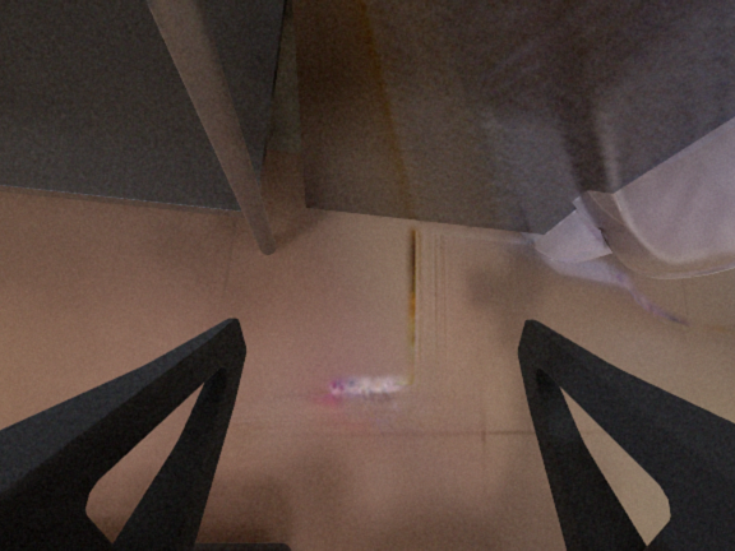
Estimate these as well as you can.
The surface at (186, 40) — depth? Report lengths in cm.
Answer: ~30.4 centimeters
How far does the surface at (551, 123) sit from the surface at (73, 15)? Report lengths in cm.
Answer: ~87.1 centimeters
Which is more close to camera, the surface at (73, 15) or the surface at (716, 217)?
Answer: the surface at (716, 217)
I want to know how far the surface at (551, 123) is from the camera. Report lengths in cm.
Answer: ~52.6 centimeters
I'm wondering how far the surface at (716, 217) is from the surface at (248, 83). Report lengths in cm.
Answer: ~83.4 centimeters
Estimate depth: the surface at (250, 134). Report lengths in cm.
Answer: ~72.3 centimeters
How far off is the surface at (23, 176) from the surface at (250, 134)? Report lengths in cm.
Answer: ~36.8 centimeters
